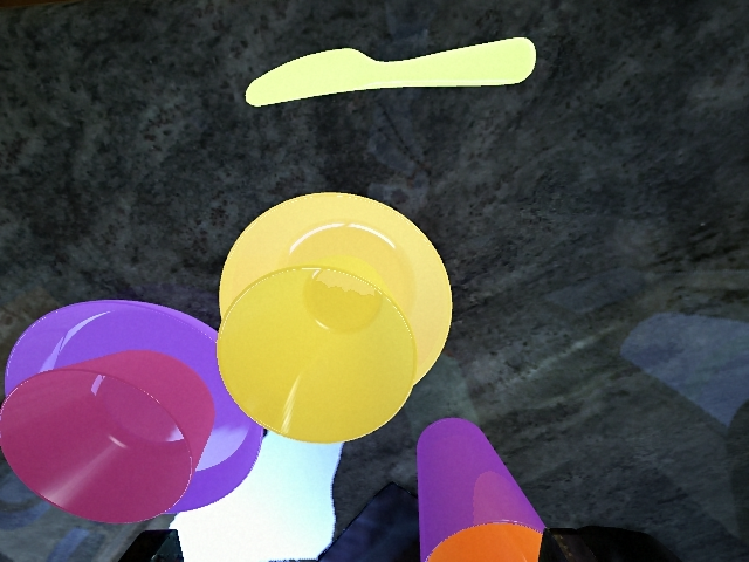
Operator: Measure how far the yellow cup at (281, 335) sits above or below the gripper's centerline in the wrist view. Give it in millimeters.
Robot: up by 19
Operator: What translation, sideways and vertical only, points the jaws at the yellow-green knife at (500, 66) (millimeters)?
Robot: right by 77, up by 168
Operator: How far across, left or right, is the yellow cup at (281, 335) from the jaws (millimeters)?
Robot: left by 48
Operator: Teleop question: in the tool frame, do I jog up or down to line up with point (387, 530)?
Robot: down
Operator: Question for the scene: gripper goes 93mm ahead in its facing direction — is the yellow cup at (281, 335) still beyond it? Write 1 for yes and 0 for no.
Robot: 0
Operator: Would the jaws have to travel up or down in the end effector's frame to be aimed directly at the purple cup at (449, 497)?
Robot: down
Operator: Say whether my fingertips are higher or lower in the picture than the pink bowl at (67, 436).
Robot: lower
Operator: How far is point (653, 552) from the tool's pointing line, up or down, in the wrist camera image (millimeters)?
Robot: down by 214
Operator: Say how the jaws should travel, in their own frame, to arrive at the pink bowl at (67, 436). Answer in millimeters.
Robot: left by 222, down by 73, forward by 102
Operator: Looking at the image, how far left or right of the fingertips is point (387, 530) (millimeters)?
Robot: right by 16
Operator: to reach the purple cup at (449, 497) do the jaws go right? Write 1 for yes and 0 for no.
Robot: 1
